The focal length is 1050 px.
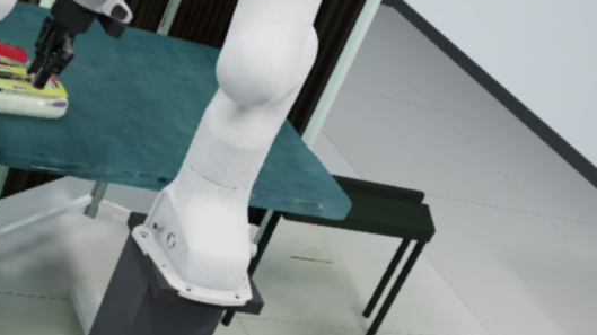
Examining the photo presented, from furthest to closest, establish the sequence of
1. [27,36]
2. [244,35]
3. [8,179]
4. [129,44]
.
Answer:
[8,179] → [129,44] → [27,36] → [244,35]

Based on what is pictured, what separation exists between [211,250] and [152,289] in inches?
4.02

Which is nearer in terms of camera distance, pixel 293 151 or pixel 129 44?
pixel 293 151

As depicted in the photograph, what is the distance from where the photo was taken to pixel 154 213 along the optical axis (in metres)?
1.600

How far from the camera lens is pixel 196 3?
9.420ft

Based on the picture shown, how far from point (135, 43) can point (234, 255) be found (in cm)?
98.3

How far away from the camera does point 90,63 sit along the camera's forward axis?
2169mm

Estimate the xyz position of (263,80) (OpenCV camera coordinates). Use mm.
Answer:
(-47, -115, 1402)

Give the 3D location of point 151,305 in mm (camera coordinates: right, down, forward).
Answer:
(-224, 211, 1592)

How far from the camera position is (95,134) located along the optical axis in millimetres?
1884

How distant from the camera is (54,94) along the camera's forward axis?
1.838 m

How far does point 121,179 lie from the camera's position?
5.964ft

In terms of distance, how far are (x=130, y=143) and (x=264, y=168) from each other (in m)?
0.288

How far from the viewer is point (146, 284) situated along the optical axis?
1578 mm

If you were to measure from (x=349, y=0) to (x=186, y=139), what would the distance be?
3.181 ft

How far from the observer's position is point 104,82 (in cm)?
211.0

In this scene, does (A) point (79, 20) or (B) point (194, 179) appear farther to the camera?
(A) point (79, 20)
